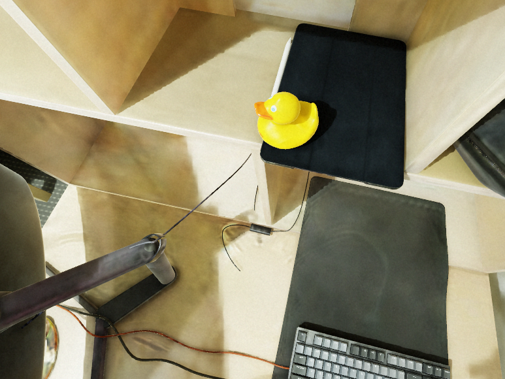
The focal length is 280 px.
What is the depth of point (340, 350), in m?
0.624
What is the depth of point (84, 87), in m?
0.316
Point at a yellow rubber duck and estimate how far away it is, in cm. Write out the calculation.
Pixel: (292, 131)
Opposite edges: (257, 124), (318, 115)
Apparent size = sqrt((318 - 257)**2 + (124 - 115)**2) = 62 px
Physical size ~ 7.2 cm
Distance = focal length * physical size / apparent size = 280 * 7.2 / 62 = 32.5 cm
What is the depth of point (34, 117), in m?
0.662
